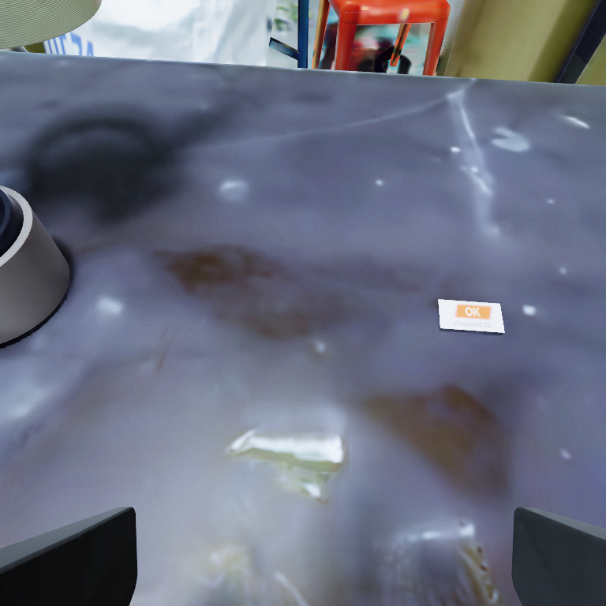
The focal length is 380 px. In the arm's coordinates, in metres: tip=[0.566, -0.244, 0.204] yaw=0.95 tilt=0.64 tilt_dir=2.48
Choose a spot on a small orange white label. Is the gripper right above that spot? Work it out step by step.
Small orange white label: pixel (469, 319)
Going straight down, the gripper lands at: (302, 545)
Error right in the image: about 0.102 m
Error up in the image: about 0.117 m
Image right, in the arm's axes = (cos(yaw), sin(yaw)) = (cos(0.95), sin(0.95)) = (0.582, 0.813)
Image up, in the arm's axes = (-sin(yaw), cos(yaw)) = (-0.813, 0.582)
Move = error right * image right + error up * image up = 0.102 * (0.582, 0.813) + 0.117 * (-0.813, 0.582) = (-0.036, 0.151) m
New position = tip + move = (0.566, -0.244) + (-0.036, 0.151) = (0.530, -0.093) m
Length of the move = sqrt((-0.036)^2 + 0.151^2) = 0.155 m
Lined up (within 0.02 m)? 0.155 >= 0.02, so no
